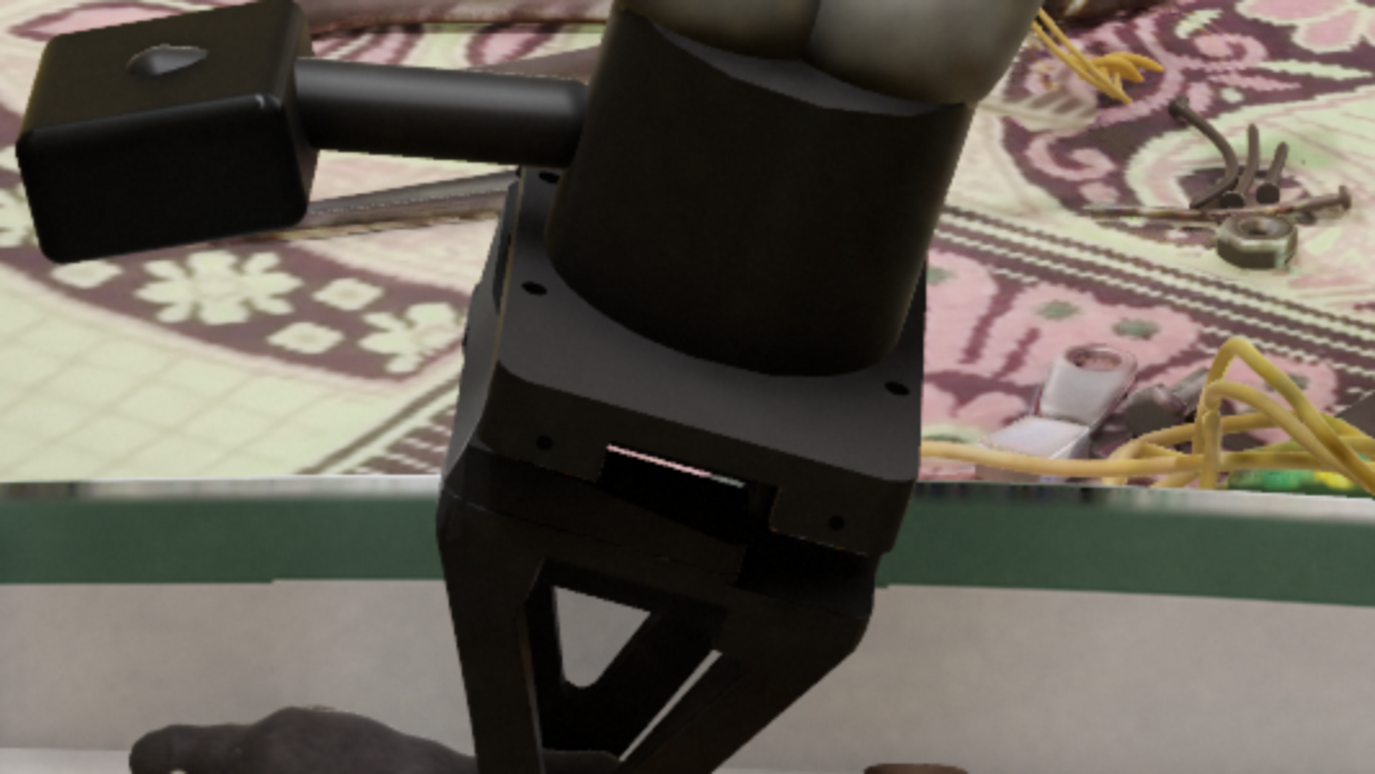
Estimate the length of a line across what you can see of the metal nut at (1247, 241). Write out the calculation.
Physical size ≈ 1.5 cm
Opposite edges: (1215, 241), (1296, 241)
Size in pixels = 1296 - 1215 = 81 px
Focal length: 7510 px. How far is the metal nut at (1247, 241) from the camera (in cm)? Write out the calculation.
Depth = focal length × physical size / size in pixels = 7510 × 1.5 / 81 = 139.1 cm
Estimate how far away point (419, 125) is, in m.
1.135
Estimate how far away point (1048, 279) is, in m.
1.415
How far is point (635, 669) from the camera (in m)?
1.206
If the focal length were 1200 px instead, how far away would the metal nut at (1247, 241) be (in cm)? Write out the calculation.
Depth = focal length × physical size / size in pixels = 1200 × 1.5 / 81 = 22.2 cm
